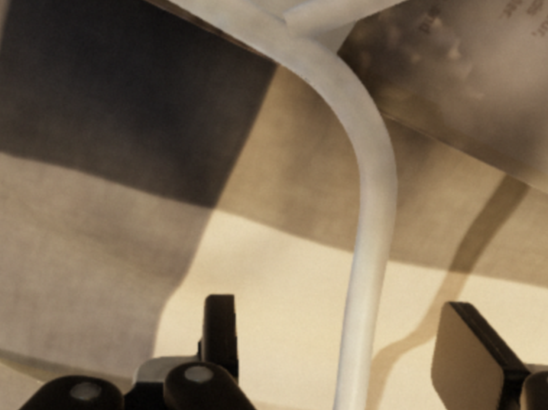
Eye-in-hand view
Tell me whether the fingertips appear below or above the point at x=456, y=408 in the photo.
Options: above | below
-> above
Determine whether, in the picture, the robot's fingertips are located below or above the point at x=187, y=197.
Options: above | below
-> below
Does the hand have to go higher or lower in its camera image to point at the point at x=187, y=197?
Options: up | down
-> up
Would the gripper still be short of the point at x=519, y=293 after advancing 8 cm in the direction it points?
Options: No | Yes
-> No
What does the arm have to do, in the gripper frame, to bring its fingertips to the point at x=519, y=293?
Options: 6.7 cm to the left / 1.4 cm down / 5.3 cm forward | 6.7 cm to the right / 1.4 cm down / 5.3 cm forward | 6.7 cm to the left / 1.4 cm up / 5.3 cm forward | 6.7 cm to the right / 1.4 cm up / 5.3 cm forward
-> 6.7 cm to the right / 1.4 cm down / 5.3 cm forward
